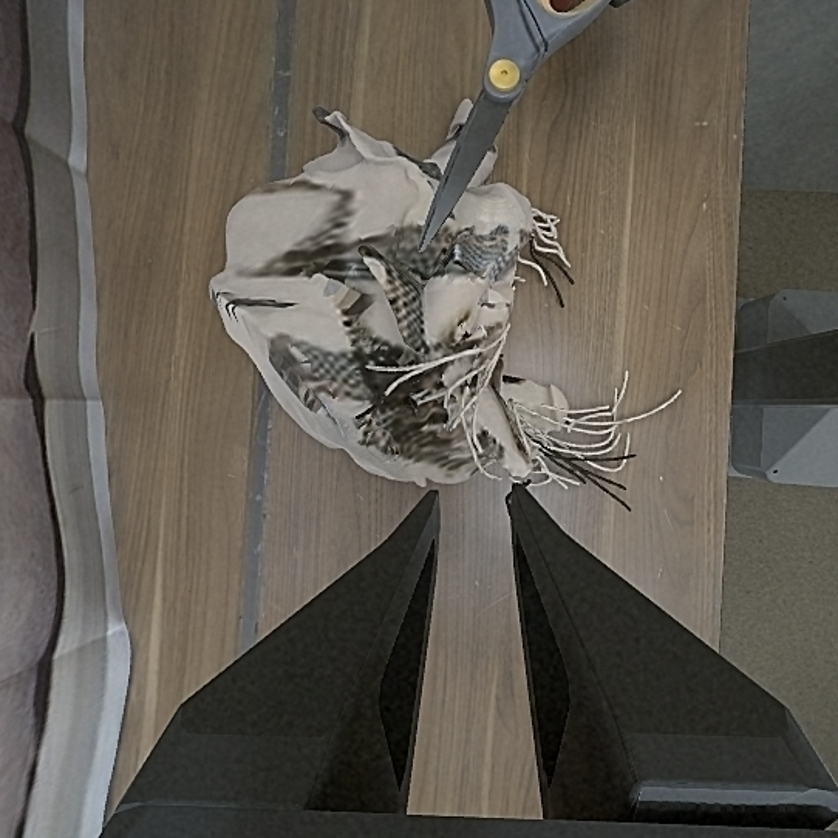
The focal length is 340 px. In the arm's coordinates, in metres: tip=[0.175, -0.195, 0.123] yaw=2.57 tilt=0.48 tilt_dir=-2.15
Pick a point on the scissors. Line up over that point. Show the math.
Scissors: at (512, 22)
Going straight down, the gripper lands at: (475, 446)
Error right in the image ≈ 0.016 m
Error up in the image ≈ 0.219 m
Image right, in the arm's axes = (cos(yaw), sin(yaw)) = (cos(2.57), sin(2.57)) = (-0.841, 0.541)
Image up, in the arm's axes = (-sin(yaw), cos(yaw)) = (-0.541, -0.841)
Move = error right · image right + error up · image up = 0.016 · (-0.841, 0.541) + 0.219 · (-0.541, -0.841) = (-0.132, -0.176) m
Target = tip + move = (0.175, -0.195) + (-0.132, -0.176) = (0.043, -0.371) m
Distance to move = √((-0.132)² + (-0.176)²) = 0.220 m
Lined up before moving (within 0.02 m)? 0.220 ≥ 0.02, so no
